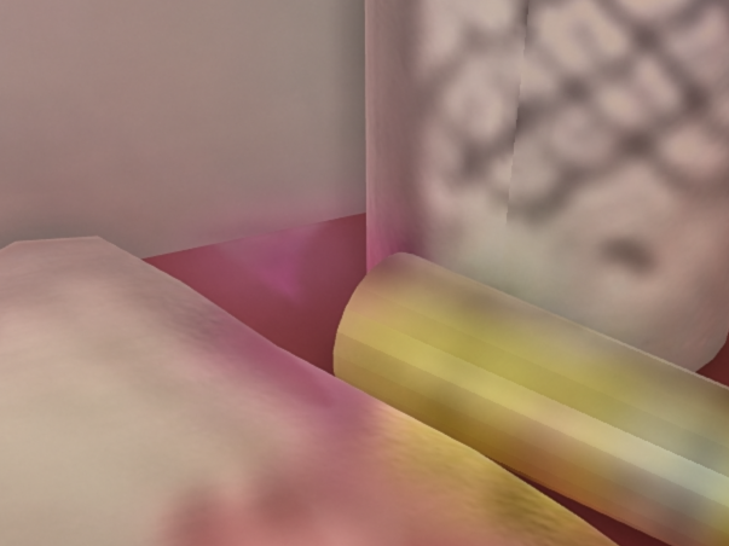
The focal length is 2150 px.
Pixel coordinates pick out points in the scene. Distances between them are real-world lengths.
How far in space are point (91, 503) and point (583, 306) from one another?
92 millimetres

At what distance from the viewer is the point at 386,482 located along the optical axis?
0.866ft

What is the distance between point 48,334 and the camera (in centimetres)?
29.4

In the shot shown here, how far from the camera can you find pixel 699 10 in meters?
0.290

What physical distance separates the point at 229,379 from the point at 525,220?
5.3 cm

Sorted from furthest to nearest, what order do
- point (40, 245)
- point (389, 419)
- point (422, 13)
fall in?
point (40, 245) > point (422, 13) > point (389, 419)

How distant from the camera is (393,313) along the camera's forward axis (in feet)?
1.000

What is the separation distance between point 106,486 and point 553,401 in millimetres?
66

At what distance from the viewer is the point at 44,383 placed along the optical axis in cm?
28.1

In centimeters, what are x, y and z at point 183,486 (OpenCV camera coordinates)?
(-2.2, 2.6, 25.9)

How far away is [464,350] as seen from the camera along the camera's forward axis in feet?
0.980

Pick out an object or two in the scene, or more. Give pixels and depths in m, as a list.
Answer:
- yellow glue stick (602, 412): 0.288 m

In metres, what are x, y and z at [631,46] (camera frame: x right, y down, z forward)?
(0.036, -0.031, 0.291)

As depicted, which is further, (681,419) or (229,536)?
(681,419)

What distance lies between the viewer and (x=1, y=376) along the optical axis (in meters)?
0.283

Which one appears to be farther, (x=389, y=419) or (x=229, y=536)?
(x=389, y=419)

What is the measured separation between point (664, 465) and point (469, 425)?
0.030 meters

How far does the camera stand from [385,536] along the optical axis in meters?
0.252
